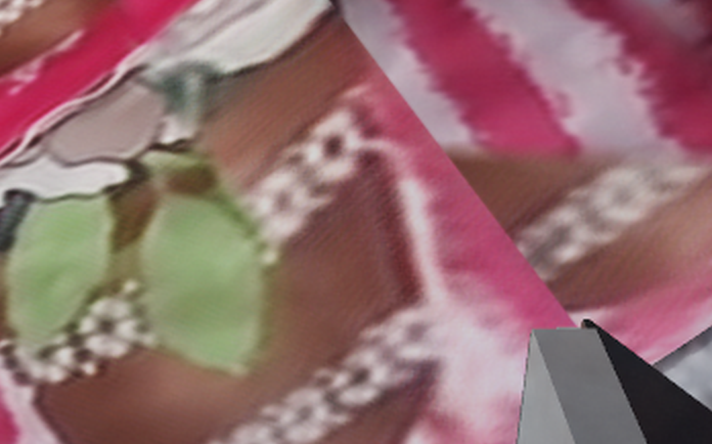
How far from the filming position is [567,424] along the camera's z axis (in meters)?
0.132

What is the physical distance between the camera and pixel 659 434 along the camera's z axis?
132 mm

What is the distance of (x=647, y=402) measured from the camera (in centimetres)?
13.6

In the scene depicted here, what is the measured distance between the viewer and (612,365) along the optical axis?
14.1 centimetres
